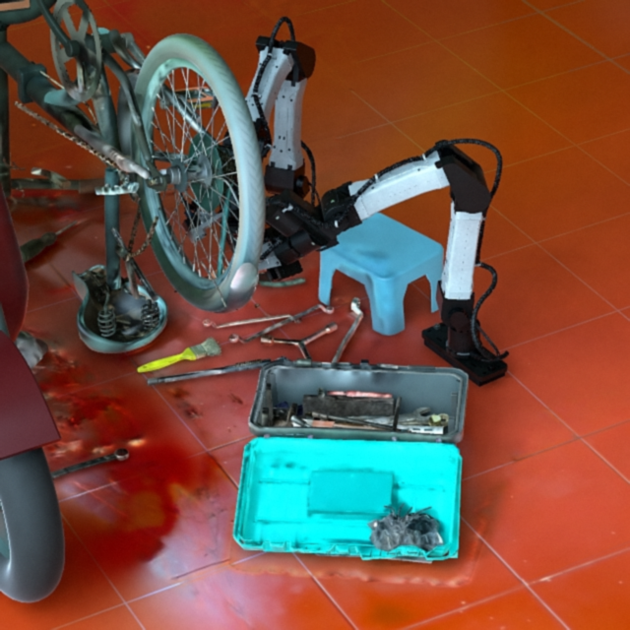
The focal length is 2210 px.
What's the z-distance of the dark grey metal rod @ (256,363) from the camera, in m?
4.33 m
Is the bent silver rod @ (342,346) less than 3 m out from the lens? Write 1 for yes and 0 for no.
0
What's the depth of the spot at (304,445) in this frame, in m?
3.99 m
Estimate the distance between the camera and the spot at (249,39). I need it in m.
5.55 m
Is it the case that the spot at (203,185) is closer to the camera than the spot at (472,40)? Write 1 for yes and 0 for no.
1
